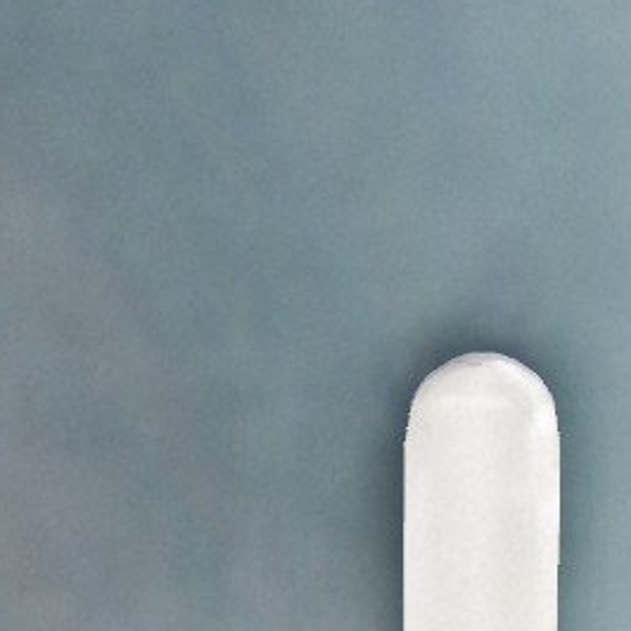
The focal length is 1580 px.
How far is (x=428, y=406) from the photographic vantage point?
0.322 feet

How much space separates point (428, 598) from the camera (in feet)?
0.342

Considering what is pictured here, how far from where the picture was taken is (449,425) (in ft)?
0.323

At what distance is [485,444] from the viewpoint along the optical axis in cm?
9.9

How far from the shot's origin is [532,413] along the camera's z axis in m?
0.098

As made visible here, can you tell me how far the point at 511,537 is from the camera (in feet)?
0.333
